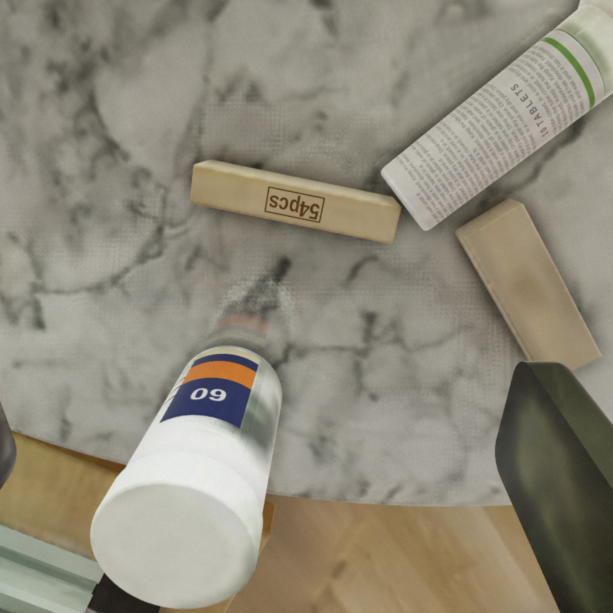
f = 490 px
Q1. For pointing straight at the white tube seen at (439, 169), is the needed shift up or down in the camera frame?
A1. Up

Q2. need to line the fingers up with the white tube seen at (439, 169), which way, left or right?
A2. Right

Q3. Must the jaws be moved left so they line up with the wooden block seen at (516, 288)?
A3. No

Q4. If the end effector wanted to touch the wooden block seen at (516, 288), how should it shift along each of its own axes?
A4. Right 9.1 cm, down 3.4 cm, forward 10.1 cm

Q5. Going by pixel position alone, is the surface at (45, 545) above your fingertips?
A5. No

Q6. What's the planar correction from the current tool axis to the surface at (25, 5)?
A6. Left 9.4 cm, up 6.3 cm

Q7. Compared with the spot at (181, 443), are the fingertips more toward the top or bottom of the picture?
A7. Top

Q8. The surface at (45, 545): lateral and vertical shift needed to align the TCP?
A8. Left 15.2 cm, down 22.1 cm

